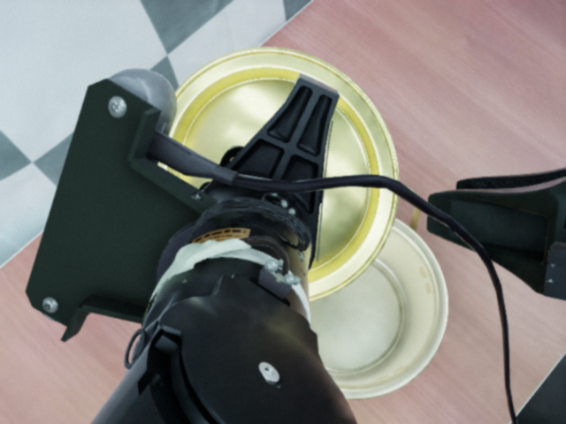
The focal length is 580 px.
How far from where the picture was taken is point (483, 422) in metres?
0.518

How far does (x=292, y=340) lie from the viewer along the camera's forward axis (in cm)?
16.0

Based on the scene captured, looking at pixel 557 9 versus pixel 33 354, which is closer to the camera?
pixel 33 354

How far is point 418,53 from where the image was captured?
0.650m

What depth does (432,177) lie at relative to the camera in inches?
23.57

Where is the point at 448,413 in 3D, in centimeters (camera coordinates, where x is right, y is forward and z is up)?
(15.0, 52.1, -18.3)

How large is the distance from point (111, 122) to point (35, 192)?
373 mm

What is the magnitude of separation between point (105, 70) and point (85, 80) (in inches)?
0.82

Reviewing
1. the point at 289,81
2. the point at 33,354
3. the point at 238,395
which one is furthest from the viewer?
the point at 33,354

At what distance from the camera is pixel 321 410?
0.139 meters

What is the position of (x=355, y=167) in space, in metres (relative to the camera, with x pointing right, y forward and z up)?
(0.045, 0.359, 0.028)

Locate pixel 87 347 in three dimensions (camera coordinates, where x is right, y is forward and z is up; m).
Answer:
(-0.184, 0.542, -0.128)

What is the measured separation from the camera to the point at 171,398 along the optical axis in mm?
125

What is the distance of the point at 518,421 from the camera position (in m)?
1.213

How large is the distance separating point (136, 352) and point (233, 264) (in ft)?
0.139

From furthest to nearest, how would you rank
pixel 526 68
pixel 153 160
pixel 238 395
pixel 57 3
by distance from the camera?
pixel 526 68 → pixel 57 3 → pixel 153 160 → pixel 238 395

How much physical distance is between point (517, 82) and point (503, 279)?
22.6 centimetres

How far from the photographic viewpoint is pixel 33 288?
25.5 centimetres

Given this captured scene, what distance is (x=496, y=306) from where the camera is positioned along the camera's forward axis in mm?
553

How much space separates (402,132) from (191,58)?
234 mm

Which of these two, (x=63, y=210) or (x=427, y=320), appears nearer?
(x=63, y=210)

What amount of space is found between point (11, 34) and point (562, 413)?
4.095 ft

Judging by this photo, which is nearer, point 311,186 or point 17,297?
point 311,186
